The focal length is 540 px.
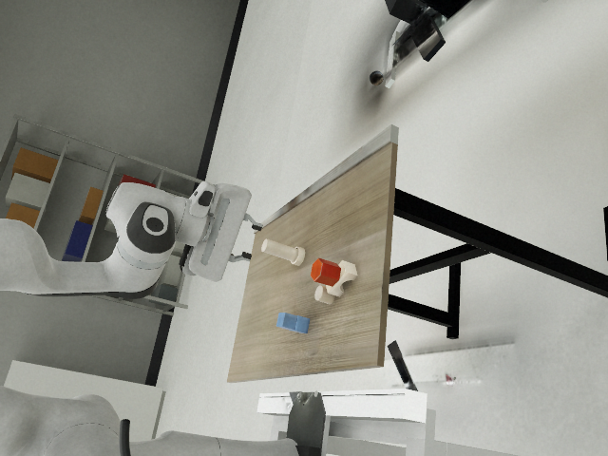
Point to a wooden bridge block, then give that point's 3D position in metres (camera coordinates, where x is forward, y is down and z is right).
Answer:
(346, 270), at (0.937, 0.074, 0.074)

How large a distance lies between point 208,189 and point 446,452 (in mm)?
617

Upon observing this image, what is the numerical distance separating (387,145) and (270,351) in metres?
0.512

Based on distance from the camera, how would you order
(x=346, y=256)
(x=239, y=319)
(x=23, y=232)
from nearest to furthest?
(x=23, y=232) → (x=346, y=256) → (x=239, y=319)

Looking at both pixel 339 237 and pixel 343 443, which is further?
pixel 343 443

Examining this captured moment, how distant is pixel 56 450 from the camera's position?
0.733 meters

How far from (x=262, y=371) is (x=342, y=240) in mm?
362

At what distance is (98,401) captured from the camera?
2.808ft

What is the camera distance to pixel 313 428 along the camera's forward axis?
92.2 centimetres

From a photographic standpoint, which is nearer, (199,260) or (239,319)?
(199,260)

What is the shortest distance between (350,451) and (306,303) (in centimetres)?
37.7

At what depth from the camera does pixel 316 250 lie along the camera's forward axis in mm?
1120

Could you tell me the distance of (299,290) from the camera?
1134 mm

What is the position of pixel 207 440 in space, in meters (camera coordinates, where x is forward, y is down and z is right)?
(0.857, 0.339, -0.154)

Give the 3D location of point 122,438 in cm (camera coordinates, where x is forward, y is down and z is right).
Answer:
(63.9, 25.1, -21.7)

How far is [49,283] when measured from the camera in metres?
0.879

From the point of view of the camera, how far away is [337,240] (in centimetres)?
105.1

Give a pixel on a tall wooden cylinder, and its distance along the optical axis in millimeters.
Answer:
[268, 244], 1136 millimeters

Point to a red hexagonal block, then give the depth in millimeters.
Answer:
(329,277), 933 millimeters

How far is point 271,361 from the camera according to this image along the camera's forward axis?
1151 mm
